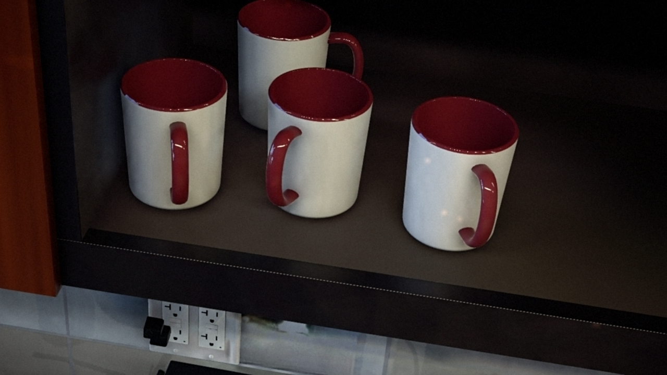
Query: Note to self: check how much farther the spot at [598, 106] is from the camera than the mug seen at [454, 187]. Use mm. Answer in JSON.
Result: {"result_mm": 248}
Query: Between the spot at [255, 173] and the spot at [215, 339], which is further from where the shot was taken? Answer in JSON.
Result: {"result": "spot at [215, 339]"}
Query: From where this photo was taken, how far away is the spot at [338, 83]? Use mm. Answer in JSON.
Result: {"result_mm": 861}
Query: Any idea how far the mug seen at [454, 187] is from the spot at [215, 339]? Use mm. Answer in JSON.
Result: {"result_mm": 599}
Query: how much behind the spot at [276, 118] is the spot at [523, 100]
Use mm. Answer in JSON.
Result: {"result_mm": 225}
Query: Checking: how far is the spot at [214, 310] from my camera right now? Use mm. Answer in JSON.
Result: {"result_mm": 1284}
